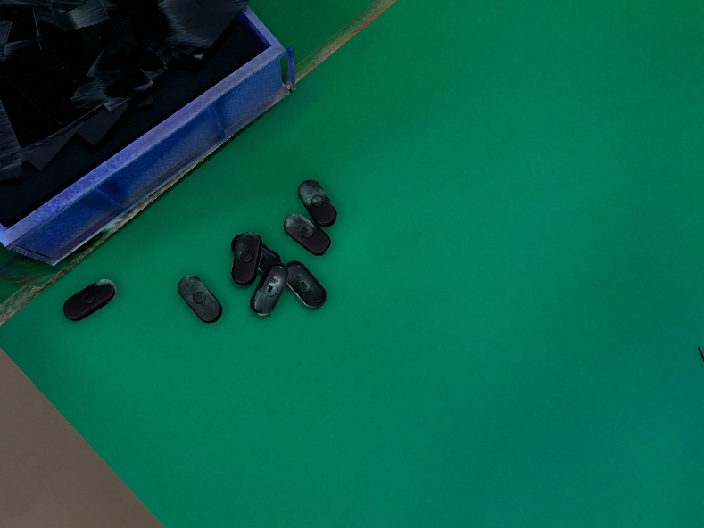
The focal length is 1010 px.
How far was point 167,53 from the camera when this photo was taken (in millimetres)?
802

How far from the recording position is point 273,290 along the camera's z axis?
0.81 metres

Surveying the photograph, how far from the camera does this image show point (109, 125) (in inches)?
30.16

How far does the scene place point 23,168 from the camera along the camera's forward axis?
76.6cm

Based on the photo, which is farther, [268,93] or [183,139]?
[268,93]

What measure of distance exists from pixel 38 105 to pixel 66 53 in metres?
0.05

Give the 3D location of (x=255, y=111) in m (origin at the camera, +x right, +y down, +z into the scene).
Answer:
(-0.083, -0.131, 0.861)

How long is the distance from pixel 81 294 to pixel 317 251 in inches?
7.54

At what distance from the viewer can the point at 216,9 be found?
820 millimetres

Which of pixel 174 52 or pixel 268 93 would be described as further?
pixel 268 93

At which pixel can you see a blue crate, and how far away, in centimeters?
(151,157), 79.2 centimeters

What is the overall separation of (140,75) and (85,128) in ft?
0.20

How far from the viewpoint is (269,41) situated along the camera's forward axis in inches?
32.17

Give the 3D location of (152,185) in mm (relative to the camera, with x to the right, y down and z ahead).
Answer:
(-163, -64, 820)

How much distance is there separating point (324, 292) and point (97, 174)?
19.9 centimetres

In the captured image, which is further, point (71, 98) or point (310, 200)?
point (310, 200)

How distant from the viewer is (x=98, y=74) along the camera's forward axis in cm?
77.9

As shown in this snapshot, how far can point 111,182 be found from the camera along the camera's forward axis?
777 millimetres
